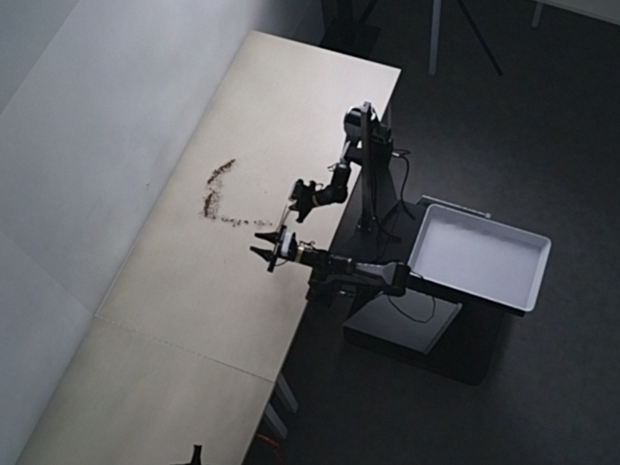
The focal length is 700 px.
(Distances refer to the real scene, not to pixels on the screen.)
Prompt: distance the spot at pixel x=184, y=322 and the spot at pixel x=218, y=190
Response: 0.55 m

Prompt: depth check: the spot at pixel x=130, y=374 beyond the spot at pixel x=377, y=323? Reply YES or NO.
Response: NO

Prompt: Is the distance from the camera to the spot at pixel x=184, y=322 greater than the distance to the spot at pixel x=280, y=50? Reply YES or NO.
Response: NO

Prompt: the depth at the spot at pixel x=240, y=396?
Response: 2.35 m

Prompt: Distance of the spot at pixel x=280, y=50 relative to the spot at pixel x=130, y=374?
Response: 1.49 m

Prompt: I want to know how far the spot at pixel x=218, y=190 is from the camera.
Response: 2.74 m

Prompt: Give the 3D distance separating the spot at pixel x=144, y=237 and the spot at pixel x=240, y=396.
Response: 0.74 m

